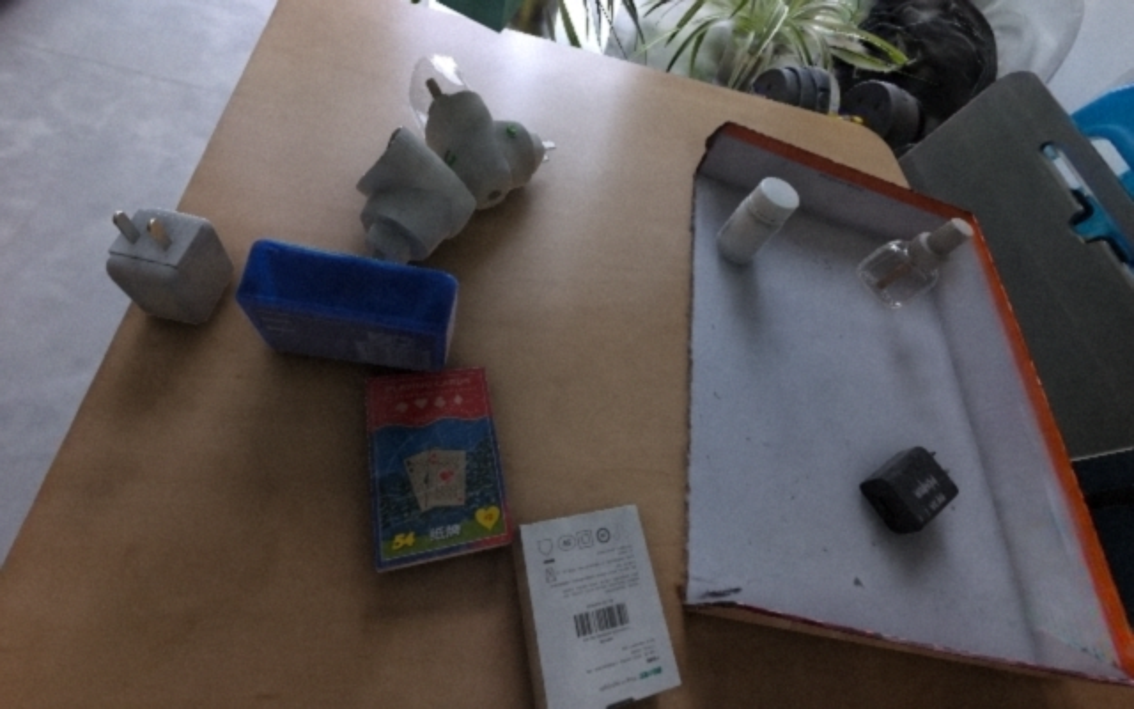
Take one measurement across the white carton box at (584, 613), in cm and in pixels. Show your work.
Actual size ~ 6.2 cm
Edges: (522, 625), (658, 599)
Size in pixels = sqrt((658 - 522)**2 + (625 - 599)**2) = 138 px
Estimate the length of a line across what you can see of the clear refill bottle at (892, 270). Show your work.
Actual size ~ 4.8 cm
Edges: (873, 251), (919, 297)
Size in pixels = sqrt((919 - 873)**2 + (297 - 251)**2) = 65 px
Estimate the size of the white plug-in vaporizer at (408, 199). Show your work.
Actual size ~ 6.3 cm
Edges: (365, 243), (444, 164)
Size in pixels = sqrt((444 - 365)**2 + (243 - 164)**2) = 112 px
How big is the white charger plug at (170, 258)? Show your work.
Actual size ~ 5.1 cm
Edges: (159, 316), (179, 213)
Size in pixels = sqrt((179 - 159)**2 + (316 - 213)**2) = 105 px
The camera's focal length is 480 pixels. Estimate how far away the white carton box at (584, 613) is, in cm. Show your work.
Distance = focal length * actual size / size in pixels = 480 * 6.2 / 138 = 21.6 cm
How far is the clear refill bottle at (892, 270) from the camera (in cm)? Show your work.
Distance = focal length * actual size / size in pixels = 480 * 4.8 / 65 = 35.4 cm
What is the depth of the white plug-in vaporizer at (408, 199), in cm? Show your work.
Distance = focal length * actual size / size in pixels = 480 * 6.3 / 112 = 27.0 cm
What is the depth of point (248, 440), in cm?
22.5
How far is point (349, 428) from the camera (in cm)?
24.0
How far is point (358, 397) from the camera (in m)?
0.247
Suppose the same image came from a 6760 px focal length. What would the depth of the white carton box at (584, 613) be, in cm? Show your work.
Distance = focal length * actual size / size in pixels = 6760 * 6.2 / 138 = 303.7 cm
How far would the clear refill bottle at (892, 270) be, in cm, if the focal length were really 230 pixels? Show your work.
Distance = focal length * actual size / size in pixels = 230 * 4.8 / 65 = 17.0 cm
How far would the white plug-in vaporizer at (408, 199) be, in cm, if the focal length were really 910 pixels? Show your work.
Distance = focal length * actual size / size in pixels = 910 * 6.3 / 112 = 51.2 cm
